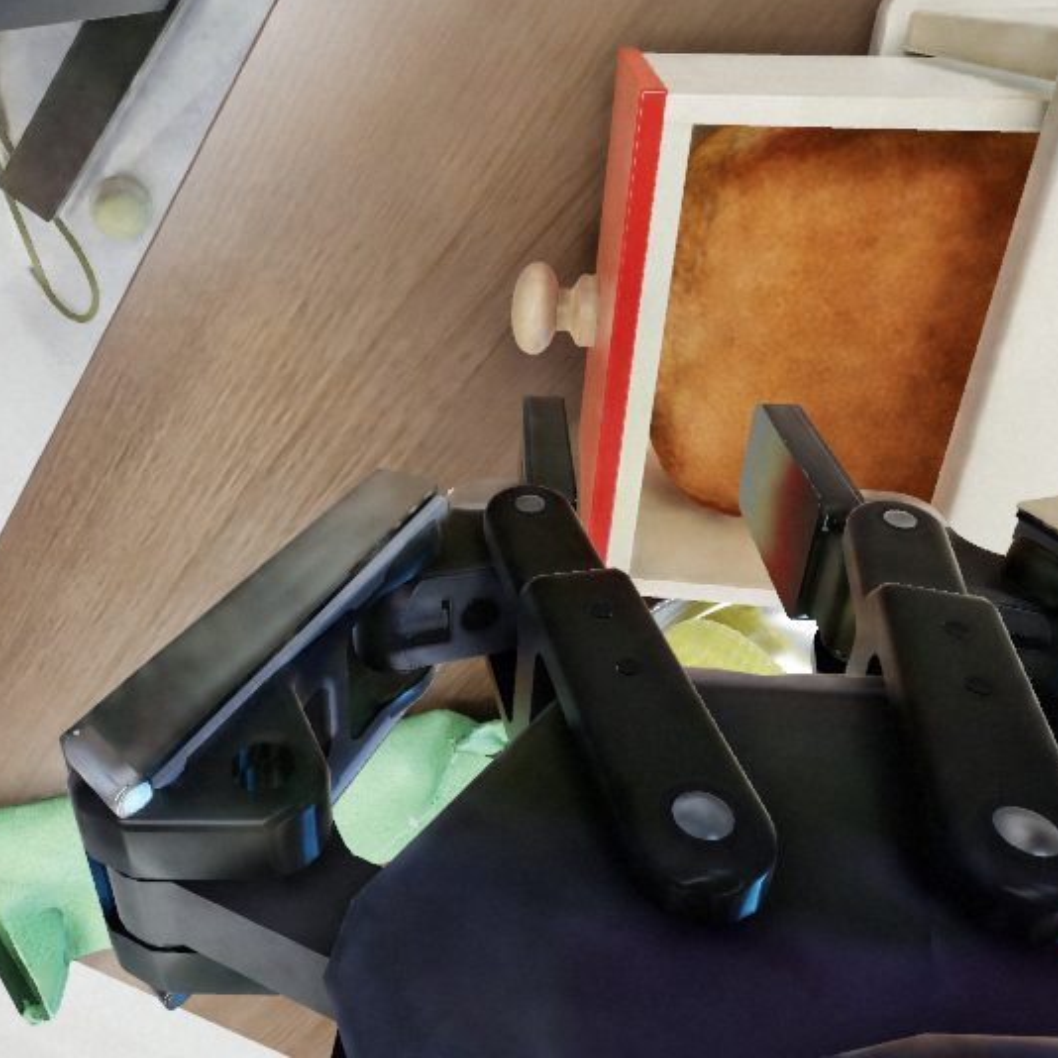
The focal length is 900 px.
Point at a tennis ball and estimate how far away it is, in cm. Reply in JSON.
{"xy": [133, 214], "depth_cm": 93.4}
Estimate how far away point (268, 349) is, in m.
0.299
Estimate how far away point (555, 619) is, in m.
0.095
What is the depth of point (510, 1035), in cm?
6.4
